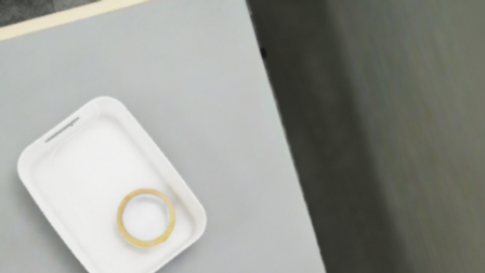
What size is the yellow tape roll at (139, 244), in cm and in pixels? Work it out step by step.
True size ≈ 9.6 cm
Edges: (146, 188), (146, 248)
Apparent size = 248 − 188 = 60 px
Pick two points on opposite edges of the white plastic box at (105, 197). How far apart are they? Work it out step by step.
True size ≈ 20.8 cm
Edges: (58, 234), (163, 154)
Apparent size = √((163 − 58)² + (234 − 154)²) = 132 px
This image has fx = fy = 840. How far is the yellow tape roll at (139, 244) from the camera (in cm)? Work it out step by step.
Depth = focal length × true size / apparent size = 840 × 9.6 / 60 = 134.4 cm
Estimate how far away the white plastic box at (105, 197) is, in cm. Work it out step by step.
Depth = focal length × true size / apparent size = 840 × 20.8 / 132 = 132.4 cm
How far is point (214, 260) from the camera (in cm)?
138.8
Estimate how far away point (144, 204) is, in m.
1.394
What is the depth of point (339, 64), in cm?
166.8
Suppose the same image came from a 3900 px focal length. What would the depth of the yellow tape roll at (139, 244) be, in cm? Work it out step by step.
Depth = focal length × true size / apparent size = 3900 × 9.6 / 60 = 624.0 cm
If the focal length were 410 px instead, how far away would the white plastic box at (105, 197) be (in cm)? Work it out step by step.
Depth = focal length × true size / apparent size = 410 × 20.8 / 132 = 64.6 cm
